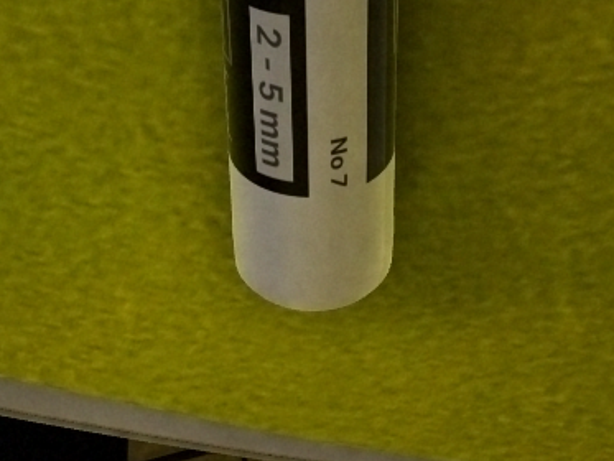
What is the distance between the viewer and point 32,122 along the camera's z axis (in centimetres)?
16.2

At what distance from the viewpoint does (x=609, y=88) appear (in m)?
0.165

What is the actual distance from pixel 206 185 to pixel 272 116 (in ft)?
0.090

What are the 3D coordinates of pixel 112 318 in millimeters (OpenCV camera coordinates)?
(-25, 11, 185)

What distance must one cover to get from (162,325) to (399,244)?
33 mm

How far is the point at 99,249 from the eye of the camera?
0.577 feet

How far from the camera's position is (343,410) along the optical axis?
20.1 centimetres

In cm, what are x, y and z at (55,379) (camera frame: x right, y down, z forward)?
(-3.4, 2.0, 19.2)

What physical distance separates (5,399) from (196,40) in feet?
0.227

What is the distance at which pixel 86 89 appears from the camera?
0.160 meters

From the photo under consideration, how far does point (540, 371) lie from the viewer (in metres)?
0.198

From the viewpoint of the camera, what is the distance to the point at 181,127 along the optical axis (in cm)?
16.4

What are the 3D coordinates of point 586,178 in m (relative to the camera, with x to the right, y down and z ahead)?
(0.033, -0.006, 0.174)

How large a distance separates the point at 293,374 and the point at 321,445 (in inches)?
0.81

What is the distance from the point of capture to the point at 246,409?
19.9cm

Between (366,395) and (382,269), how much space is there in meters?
0.040

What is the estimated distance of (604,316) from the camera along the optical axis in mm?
191
